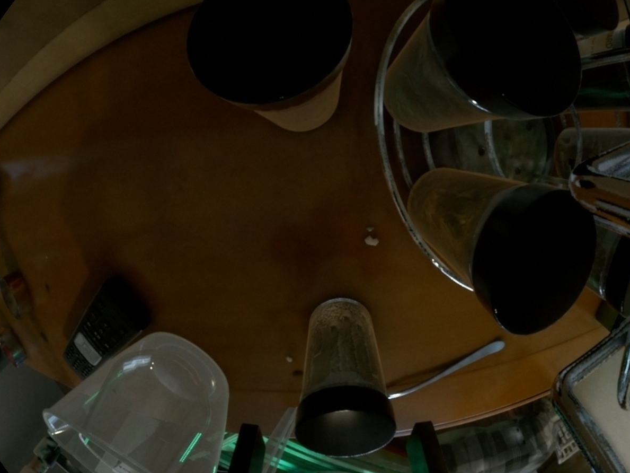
Give the 3D distance separating the surface at column 303, row 316 and the spice jar located at column 505, row 55. Reply in plain English.
The Euclidean distance from the surface at column 303, row 316 to the spice jar located at column 505, row 55 measures 17.7 centimetres.
Give the 3D distance separating the black remote control located at column 120, row 315 and the surface at column 494, row 9. Reply in plain English.
The Euclidean distance from the black remote control located at column 120, row 315 to the surface at column 494, row 9 measures 25.7 centimetres.
Give the 3D distance separating the surface at column 512, row 329 and the surface at column 517, row 387. Reply in plain English.
The Euclidean distance from the surface at column 512, row 329 to the surface at column 517, row 387 measures 25.5 centimetres.
